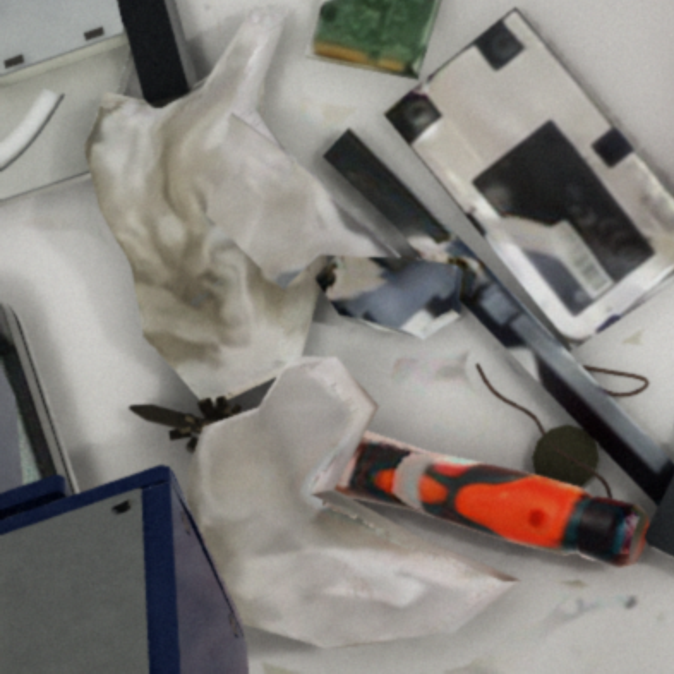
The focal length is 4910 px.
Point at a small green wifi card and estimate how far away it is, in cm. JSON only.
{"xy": [362, 7], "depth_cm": 118.5}
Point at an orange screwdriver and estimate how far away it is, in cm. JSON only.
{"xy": [595, 525], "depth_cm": 112.3}
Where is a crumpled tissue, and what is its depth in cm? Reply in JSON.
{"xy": [311, 594], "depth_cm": 111.6}
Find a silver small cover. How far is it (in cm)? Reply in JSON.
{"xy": [565, 246], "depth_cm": 115.9}
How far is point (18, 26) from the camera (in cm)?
119.1
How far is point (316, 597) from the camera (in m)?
1.115
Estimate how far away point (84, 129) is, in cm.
118.8
